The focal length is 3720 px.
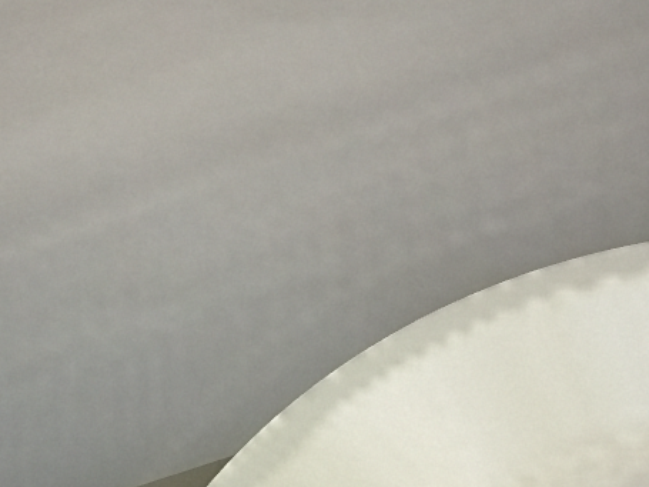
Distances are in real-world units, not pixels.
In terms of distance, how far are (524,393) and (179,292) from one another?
0.310ft

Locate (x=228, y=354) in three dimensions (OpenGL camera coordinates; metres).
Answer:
(-0.020, -0.023, -0.765)

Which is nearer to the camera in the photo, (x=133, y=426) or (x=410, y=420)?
(x=410, y=420)

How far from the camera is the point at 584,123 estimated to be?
74.7 centimetres

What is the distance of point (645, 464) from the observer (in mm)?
678

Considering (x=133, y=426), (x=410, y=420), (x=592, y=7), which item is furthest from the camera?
(x=133, y=426)

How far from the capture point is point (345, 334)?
2.530ft

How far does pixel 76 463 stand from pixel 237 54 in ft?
0.366

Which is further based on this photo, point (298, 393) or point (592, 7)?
point (298, 393)

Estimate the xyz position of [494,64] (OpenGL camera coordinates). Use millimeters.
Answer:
(33, 35, -729)

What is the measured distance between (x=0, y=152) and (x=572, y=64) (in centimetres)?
11.5

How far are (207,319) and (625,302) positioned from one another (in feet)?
0.346

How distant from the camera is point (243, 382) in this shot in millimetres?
772

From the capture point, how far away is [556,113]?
0.743 m

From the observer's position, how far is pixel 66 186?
719 millimetres

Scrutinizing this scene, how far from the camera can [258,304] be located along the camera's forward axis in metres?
0.758

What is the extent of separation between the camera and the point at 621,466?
679 millimetres

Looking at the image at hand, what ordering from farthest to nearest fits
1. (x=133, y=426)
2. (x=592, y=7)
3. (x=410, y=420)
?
(x=133, y=426) → (x=592, y=7) → (x=410, y=420)

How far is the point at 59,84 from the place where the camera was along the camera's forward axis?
0.700 m

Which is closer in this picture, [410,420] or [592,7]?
[410,420]

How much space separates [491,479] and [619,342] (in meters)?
0.035

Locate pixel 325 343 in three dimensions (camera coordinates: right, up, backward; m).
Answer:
(0.000, -0.021, -0.771)

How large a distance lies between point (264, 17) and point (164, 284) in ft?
0.228
